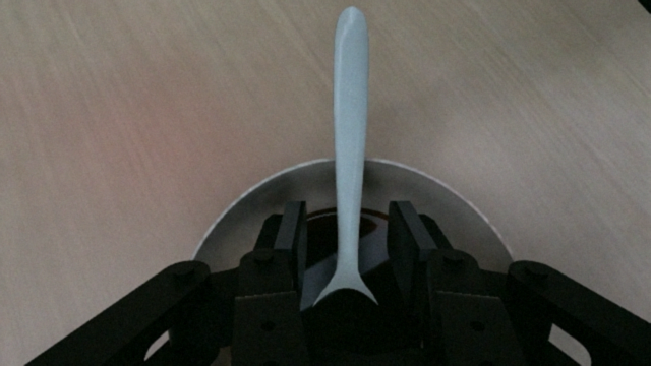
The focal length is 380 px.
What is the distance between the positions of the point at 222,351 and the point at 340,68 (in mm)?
114

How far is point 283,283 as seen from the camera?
0.086 meters

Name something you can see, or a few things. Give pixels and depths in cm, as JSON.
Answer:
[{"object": "white spoon", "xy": [352, 144], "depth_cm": 13.0}]

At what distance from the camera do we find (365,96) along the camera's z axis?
12.8 centimetres

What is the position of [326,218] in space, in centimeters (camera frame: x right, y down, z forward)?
(0.0, 1.5, 16.5)

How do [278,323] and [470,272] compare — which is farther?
[470,272]

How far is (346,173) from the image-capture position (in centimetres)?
13.3

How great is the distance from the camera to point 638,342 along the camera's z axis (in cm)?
6.9

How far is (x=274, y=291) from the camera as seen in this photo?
8.3cm

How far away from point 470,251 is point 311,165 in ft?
0.230

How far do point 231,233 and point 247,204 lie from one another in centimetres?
1.4

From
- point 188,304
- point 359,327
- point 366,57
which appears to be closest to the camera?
point 188,304

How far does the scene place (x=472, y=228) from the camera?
0.136 m

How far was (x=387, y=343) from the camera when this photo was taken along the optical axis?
150 millimetres

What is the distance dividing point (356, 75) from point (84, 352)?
0.103m

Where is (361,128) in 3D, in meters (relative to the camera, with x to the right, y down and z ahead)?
(0.012, -0.019, 0.130)

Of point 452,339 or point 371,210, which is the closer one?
point 452,339

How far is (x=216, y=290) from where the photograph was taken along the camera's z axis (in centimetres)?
9.2
